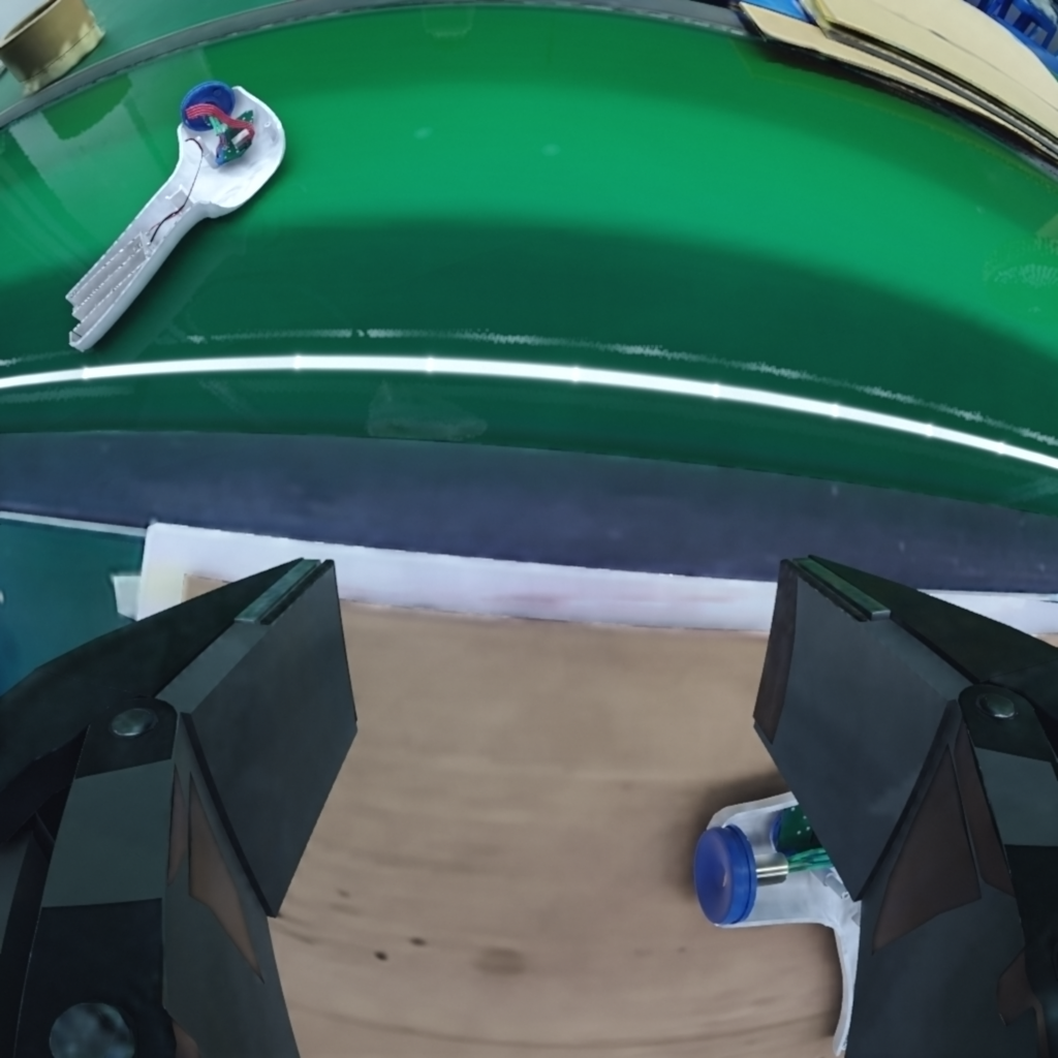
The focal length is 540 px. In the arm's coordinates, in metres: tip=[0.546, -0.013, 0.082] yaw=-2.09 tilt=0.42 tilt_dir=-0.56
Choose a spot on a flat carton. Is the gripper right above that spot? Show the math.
Flat carton: at (783, 26)
Where the gripper would land: (539, 628)
Gap right in the image ≈ 0.163 m
Gap up in the image ≈ 0.360 m
Image right, in the arm's axes = (cos(yaw), sin(yaw)) = (cos(-2.09), sin(-2.09)) = (-0.496, -0.868)
Image up, in the arm's axes = (-sin(yaw), cos(yaw)) = (0.868, -0.496)
Move = gap right · image right + gap up · image up = 0.163 · (-0.496, -0.868) + 0.360 · (0.868, -0.496) = (0.232, -0.320) m
Goal = tip + move = (0.546, -0.013) + (0.232, -0.320) = (0.778, -0.333) m
Length of the move = √(0.232² + (-0.320)²) = 0.395 m
Lined up (within 0.02 m)? 0.395 ≥ 0.02, so no
